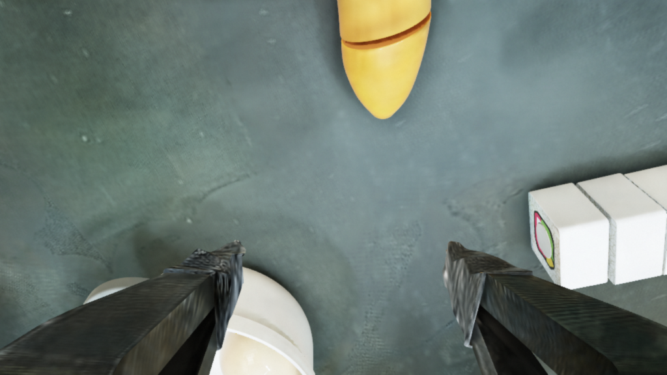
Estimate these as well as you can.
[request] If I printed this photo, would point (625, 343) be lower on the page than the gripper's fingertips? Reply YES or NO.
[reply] YES.
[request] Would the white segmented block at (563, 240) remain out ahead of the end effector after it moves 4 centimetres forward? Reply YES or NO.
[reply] YES.
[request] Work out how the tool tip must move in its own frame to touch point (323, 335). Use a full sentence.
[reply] Seen from the gripper's frame, the fingertips reach point (323, 335) by moving 0.8 centimetres left, 12.7 centimetres down and 9.0 centimetres forward.
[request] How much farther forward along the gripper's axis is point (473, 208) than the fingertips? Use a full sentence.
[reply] The axial distance from the jaws to point (473, 208) is 9.0 centimetres.
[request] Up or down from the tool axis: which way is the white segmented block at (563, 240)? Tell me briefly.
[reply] It's down.
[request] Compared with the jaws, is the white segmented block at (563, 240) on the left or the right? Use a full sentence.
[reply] The lateral correction needed for the white segmented block at (563, 240) is to the right.
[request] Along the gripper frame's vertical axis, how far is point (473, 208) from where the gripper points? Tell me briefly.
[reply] It's 3.8 centimetres down in the gripper's frame.
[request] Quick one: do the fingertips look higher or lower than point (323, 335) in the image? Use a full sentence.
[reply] In the image, the fingertips appear higher than point (323, 335).
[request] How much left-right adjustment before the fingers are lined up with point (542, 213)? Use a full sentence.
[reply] The side offset from the fingertips to point (542, 213) works out to 9.7 centimetres right.
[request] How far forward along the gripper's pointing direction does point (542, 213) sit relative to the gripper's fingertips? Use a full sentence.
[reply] To be level with point (542, 213), the gripper must still advance 7.2 centimetres.
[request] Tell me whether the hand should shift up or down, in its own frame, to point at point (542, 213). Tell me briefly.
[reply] Move down.
